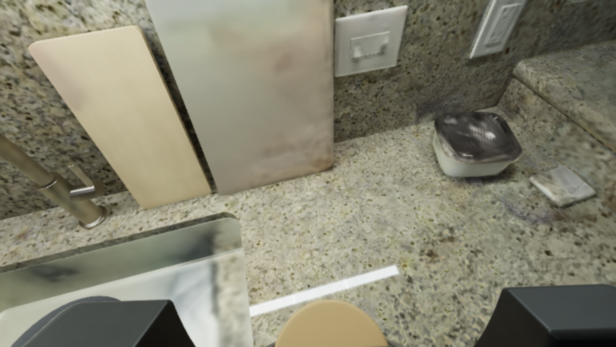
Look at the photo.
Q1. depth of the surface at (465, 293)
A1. 0.419 metres

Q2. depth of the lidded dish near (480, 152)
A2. 0.505 metres

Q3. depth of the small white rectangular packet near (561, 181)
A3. 0.517 metres

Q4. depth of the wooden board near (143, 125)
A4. 0.441 metres

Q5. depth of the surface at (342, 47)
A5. 0.456 metres

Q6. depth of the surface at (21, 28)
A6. 0.340 metres

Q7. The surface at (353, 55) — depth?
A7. 0.468 metres

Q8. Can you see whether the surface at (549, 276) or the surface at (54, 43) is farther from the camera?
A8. the surface at (549, 276)

